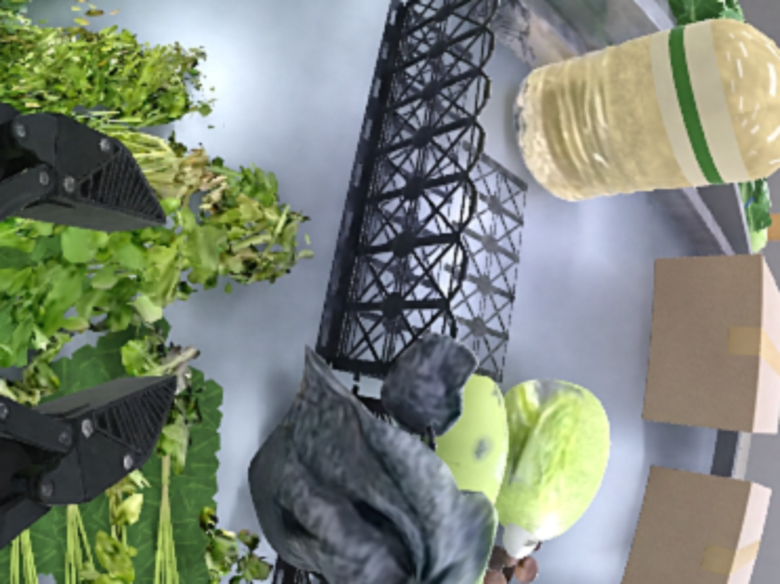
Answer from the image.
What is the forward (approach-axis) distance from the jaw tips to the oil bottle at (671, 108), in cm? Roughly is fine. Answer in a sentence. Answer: Ignoring sideways offset, the oil bottle at (671, 108) is ahead of the fingertips along the gripper's pointing direction by 22 cm.
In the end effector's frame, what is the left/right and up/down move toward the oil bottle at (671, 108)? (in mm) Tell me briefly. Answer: Move 345 mm right and 180 mm up.
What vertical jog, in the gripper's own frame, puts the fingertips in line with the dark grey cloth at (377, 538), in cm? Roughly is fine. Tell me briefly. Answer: It's 13 cm down.
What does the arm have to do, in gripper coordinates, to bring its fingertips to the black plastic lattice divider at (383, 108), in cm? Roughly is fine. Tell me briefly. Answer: It's 9 cm right, 17 cm up and 24 cm forward.
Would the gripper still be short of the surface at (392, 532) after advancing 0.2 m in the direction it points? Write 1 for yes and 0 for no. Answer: 0
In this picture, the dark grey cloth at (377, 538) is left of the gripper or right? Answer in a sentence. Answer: Relative to my fingers, the dark grey cloth at (377, 538) is on my right.
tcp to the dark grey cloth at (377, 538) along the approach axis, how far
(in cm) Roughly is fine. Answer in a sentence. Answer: The axial distance from the jaws to the dark grey cloth at (377, 538) is 8 cm.
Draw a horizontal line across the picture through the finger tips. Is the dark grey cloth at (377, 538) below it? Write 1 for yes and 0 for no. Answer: 1.
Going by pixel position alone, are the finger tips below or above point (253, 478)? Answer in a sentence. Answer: In the picture, the finger tips are above point (253, 478).
